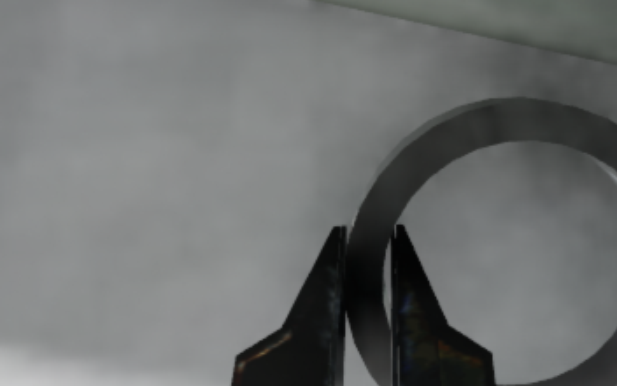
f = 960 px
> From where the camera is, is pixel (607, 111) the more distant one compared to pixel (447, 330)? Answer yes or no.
yes
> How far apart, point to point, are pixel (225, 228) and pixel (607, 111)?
approx. 74 mm
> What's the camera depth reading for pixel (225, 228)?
approx. 181 mm
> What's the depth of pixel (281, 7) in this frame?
approx. 175 mm
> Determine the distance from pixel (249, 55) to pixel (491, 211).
approx. 53 mm
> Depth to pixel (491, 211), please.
approx. 177 mm
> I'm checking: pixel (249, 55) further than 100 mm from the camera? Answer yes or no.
yes
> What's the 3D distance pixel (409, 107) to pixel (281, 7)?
approx. 30 mm
